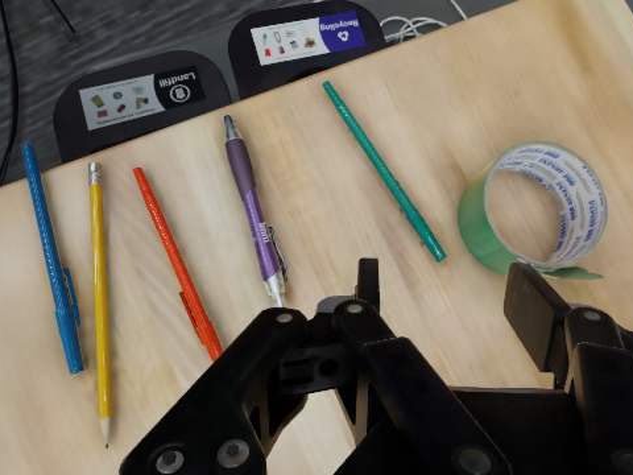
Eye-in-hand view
[INFO] pixel (543, 195) to the green tape at (583, 221) dist: 0.039 metres.
[INFO] camera-to-blue writing utensil at (61, 300) distance: 0.289 metres.
[INFO] sensor-to-green writing utensil at (401, 199) distance: 0.309 metres.
[INFO] the red-orange pen at (193, 298) distance from lens: 0.291 metres.
[INFO] estimated depth of the purple pen at (252, 207): 0.300 metres.
